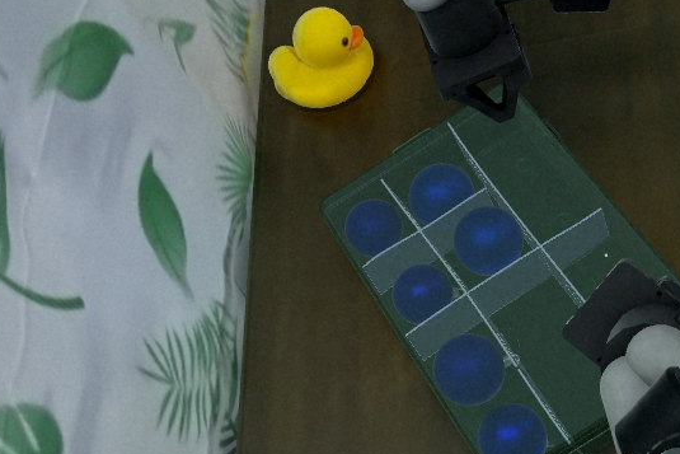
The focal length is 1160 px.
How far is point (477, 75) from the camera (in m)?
0.840
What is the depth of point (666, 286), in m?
0.734
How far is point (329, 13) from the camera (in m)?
1.059
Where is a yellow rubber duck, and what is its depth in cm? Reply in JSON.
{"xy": [324, 70], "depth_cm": 107.7}
